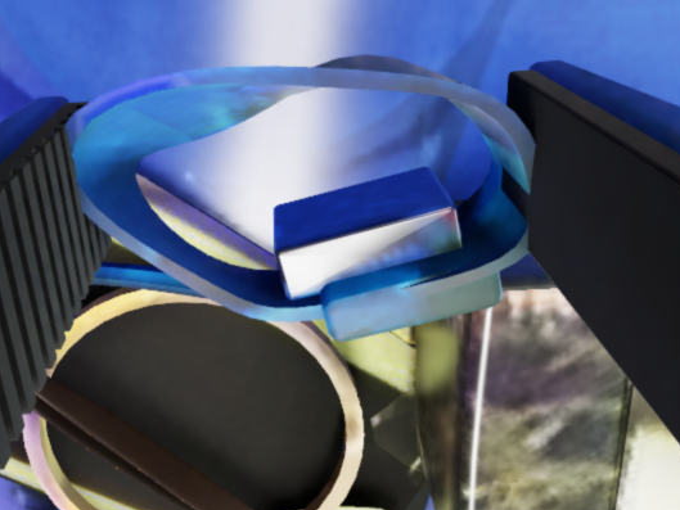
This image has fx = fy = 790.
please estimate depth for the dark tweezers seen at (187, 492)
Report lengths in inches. 7.4in
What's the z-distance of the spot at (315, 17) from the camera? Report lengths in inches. 6.8in
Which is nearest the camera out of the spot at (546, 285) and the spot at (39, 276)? the spot at (39, 276)
